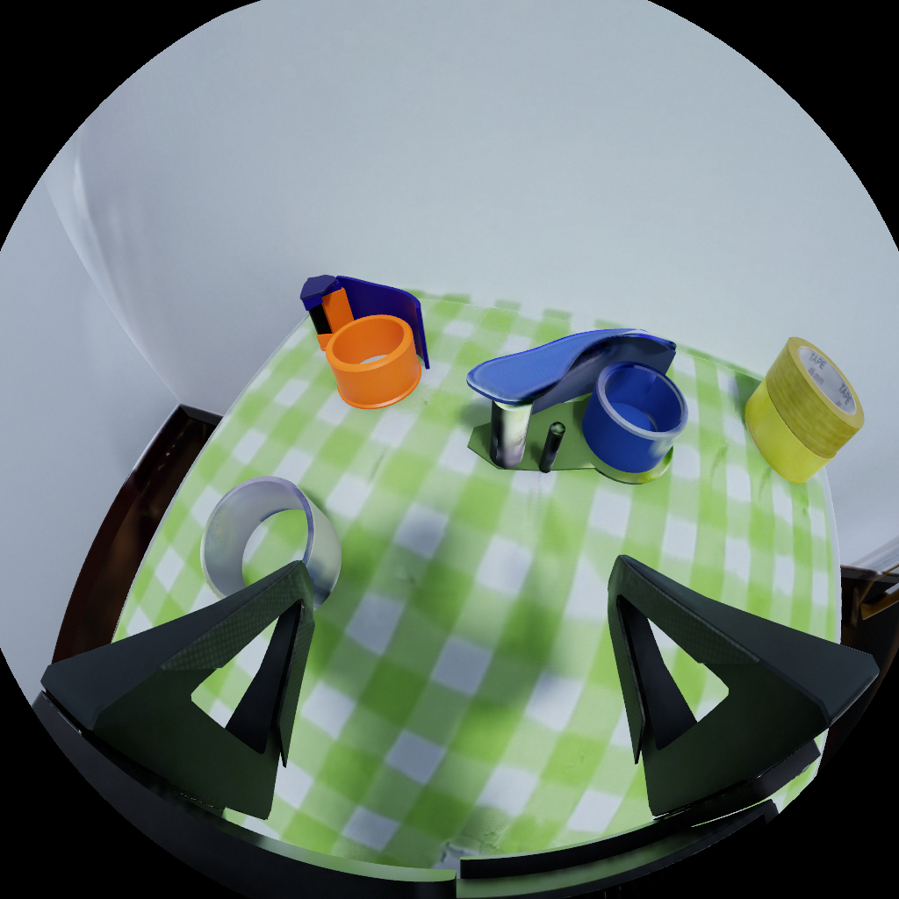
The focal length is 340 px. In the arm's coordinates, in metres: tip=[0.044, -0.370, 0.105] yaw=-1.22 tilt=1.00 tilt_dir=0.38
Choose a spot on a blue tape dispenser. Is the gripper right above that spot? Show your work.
Blue tape dispenser: at (523, 394)
Where the gripper would land: (465, 616)
Error right in the image: about 0.036 m
Error up in the image: about 0.107 m
Image right, in the arm's axes = (cos(yaw), sin(yaw)) = (cos(-1.22), sin(-1.22)) = (0.344, -0.939)
Image up, in the arm's axes = (-sin(yaw), cos(yaw)) = (0.939, 0.344)
Move = error right * image right + error up * image up = 0.036 * (0.344, -0.939) + 0.107 * (0.939, 0.344) = (0.113, 0.003) m
Goal = tip + move = (0.044, -0.370) + (0.113, 0.003) = (0.157, -0.367) m
Length of the move = sqrt(0.113^2 + 0.003^2) = 0.113 m
Lined up (within 0.02 m)? 0.113 >= 0.02, so no
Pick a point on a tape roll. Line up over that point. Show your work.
Tape roll: at (222, 524)
Where the gripper would land: (465, 616)
Error right in the image: about -0.157 m
Error up in the image: about 0.043 m
Image right, in the arm's axes = (cos(yaw), sin(yaw)) = (cos(-1.22), sin(-1.22)) = (0.344, -0.939)
Image up, in the arm's axes = (-sin(yaw), cos(yaw)) = (0.939, 0.344)
Move = error right * image right + error up * image up = -0.157 * (0.344, -0.939) + 0.043 * (0.939, 0.344) = (-0.014, 0.162) m
Goal = tip + move = (0.044, -0.370) + (-0.014, 0.162) = (0.030, -0.208) m
Length of the move = sqrt((-0.014)^2 + 0.162^2) = 0.163 m
Lined up to begin with (within 0.02 m)? 0.163 >= 0.02, so no
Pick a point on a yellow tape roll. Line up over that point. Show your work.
Yellow tape roll: at (826, 409)
Where the gripper would land: (465, 616)
Error right in the image: about 0.288 m
Error up in the image: about 0.085 m
Image right, in the arm's axes = (cos(yaw), sin(yaw)) = (cos(-1.22), sin(-1.22)) = (0.344, -0.939)
Image up, in the arm's axes = (-sin(yaw), cos(yaw)) = (0.939, 0.344)
Move = error right * image right + error up * image up = 0.288 * (0.344, -0.939) + 0.085 * (0.939, 0.344) = (0.179, -0.241) m
Goal = tip + move = (0.044, -0.370) + (0.179, -0.241) = (0.223, -0.611) m
Length of the move = sqrt(0.179^2 + (-0.241)^2) = 0.300 m
Lined up to begin with (within 0.02 m)? 0.300 >= 0.02, so no
